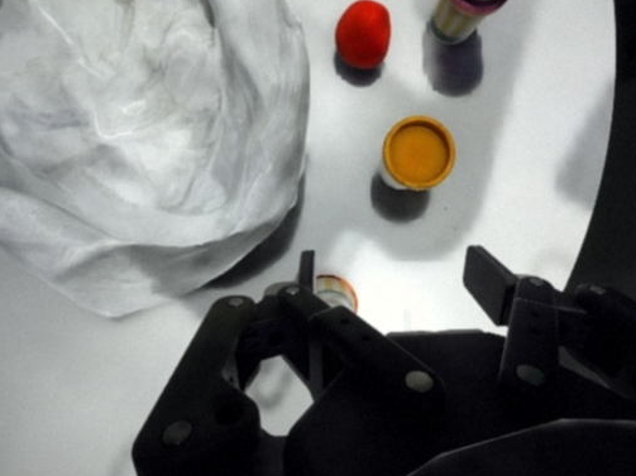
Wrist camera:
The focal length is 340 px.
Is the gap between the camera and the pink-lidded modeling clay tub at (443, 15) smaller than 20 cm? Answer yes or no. no
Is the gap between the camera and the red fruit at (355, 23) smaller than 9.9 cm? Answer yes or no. no
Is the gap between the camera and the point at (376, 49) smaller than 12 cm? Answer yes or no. no
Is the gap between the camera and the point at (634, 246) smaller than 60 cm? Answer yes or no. no
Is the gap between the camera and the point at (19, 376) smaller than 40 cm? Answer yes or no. yes
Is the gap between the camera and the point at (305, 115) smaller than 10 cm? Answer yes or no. no
